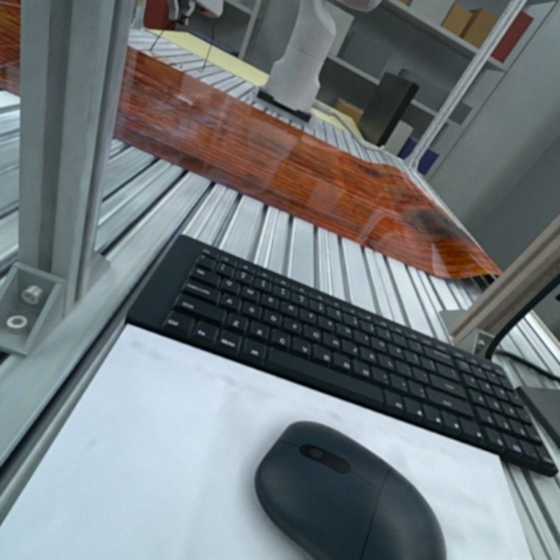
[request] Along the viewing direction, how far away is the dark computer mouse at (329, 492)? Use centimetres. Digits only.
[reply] 16.4
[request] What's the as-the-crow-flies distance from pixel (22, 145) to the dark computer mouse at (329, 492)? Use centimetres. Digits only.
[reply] 21.8
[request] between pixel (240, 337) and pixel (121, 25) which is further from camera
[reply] pixel (240, 337)
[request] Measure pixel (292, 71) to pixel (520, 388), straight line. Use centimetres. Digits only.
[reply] 95.1
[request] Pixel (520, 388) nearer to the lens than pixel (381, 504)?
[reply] No.
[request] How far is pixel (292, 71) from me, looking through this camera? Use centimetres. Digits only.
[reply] 98.0
